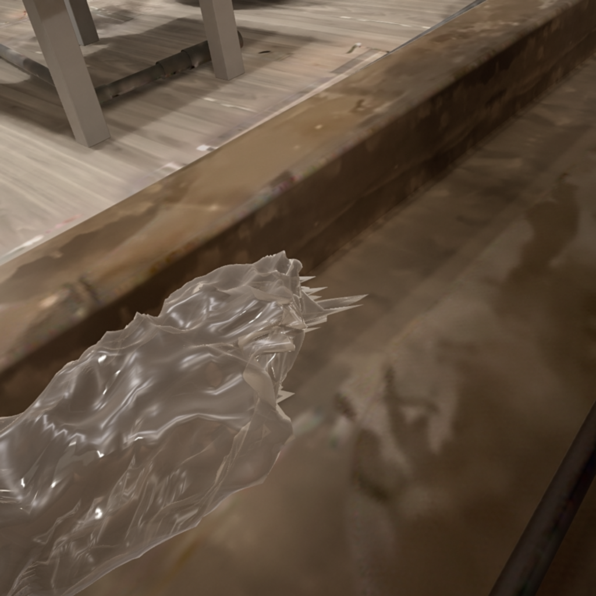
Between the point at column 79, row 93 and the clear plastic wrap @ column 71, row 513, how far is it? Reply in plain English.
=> The straight-line distance between the clear plastic wrap @ column 71, row 513 and the point at column 79, row 93 is 29.9 inches.
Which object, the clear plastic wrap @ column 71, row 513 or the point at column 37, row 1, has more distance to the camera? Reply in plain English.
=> Between the clear plastic wrap @ column 71, row 513 and the point at column 37, row 1, the one lying at greater depth is the point at column 37, row 1.
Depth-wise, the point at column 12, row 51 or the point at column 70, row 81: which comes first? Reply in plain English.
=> Depth-wise, of the point at column 12, row 51 and the point at column 70, row 81, the nearer is the point at column 70, row 81.
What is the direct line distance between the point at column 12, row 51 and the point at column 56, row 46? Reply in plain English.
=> The point at column 12, row 51 and the point at column 56, row 46 are 21.3 inches apart.
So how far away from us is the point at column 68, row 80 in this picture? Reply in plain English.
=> The distance between the camera and the point at column 68, row 80 comes out to 33.4 inches.
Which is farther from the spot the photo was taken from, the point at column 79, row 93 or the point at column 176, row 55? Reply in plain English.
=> Between the point at column 79, row 93 and the point at column 176, row 55, the object deeper in the scene is the point at column 176, row 55.
